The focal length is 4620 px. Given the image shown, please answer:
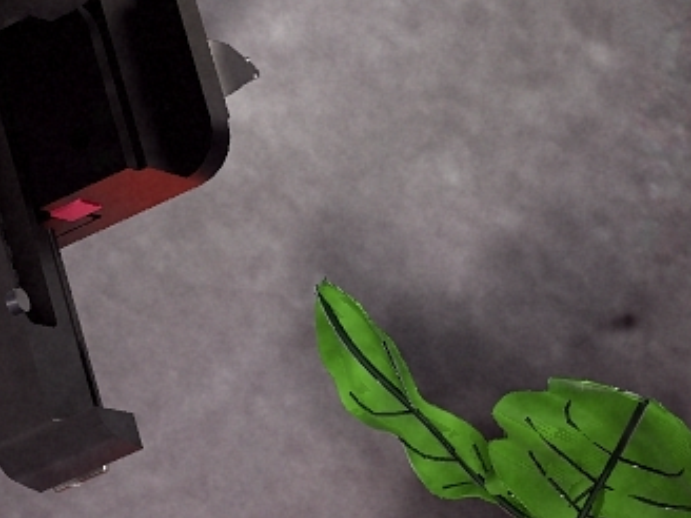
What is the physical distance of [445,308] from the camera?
0.845 metres

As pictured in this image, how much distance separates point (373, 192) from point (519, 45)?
0.040m

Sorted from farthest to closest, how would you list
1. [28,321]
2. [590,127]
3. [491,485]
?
1. [590,127]
2. [491,485]
3. [28,321]

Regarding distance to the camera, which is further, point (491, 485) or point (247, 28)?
point (247, 28)

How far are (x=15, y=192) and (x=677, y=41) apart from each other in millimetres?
257

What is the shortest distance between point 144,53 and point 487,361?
217 mm

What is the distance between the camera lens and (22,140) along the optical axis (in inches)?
24.83

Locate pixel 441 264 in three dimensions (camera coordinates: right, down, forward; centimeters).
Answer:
(1.8, 0.1, 84.8)

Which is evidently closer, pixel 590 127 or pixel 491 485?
pixel 491 485

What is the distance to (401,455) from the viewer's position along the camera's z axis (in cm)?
83.4

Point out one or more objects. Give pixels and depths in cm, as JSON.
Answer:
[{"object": "carrot", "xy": [571, 430], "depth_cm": 79.1}]

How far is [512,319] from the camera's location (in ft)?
2.770

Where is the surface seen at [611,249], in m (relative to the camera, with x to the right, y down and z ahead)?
(0.049, -0.002, 0.849)

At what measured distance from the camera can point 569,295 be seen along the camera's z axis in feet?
2.775

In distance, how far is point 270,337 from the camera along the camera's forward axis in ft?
2.764

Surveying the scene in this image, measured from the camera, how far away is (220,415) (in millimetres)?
837

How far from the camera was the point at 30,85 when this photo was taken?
631 mm

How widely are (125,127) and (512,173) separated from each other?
237mm
